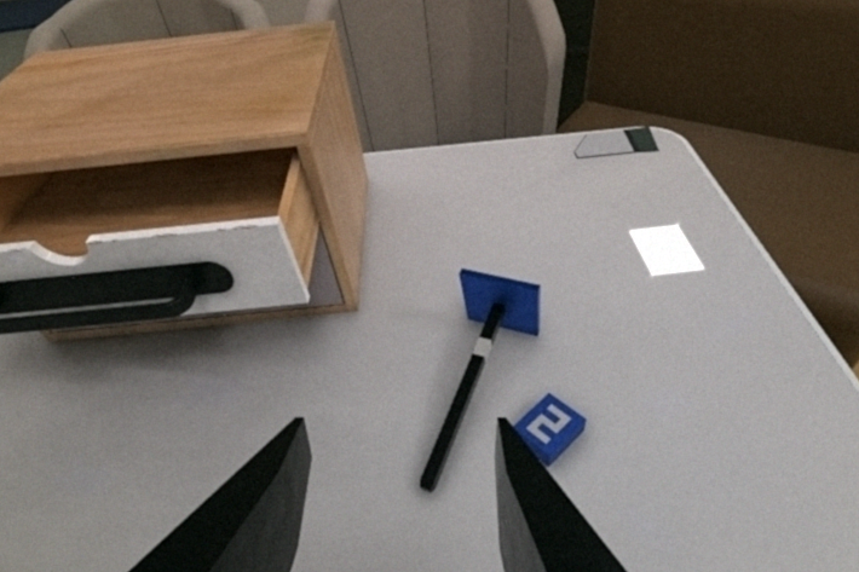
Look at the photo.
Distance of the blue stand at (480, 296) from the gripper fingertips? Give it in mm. 417 millimetres
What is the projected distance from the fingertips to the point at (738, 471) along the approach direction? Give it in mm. 217 millimetres
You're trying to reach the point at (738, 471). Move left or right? right
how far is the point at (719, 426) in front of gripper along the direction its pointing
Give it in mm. 258 millimetres
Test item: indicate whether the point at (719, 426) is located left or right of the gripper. right
